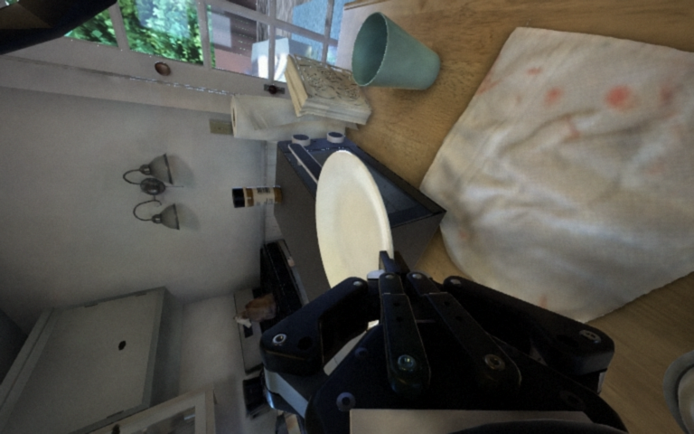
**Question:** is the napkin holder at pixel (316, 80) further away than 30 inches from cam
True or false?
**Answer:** False

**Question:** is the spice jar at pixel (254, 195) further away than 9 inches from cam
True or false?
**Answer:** True

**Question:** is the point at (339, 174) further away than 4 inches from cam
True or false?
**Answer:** True

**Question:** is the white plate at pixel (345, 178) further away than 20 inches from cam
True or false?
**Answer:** False

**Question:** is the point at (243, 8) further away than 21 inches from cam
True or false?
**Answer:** True

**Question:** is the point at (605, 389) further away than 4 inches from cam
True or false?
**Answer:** True

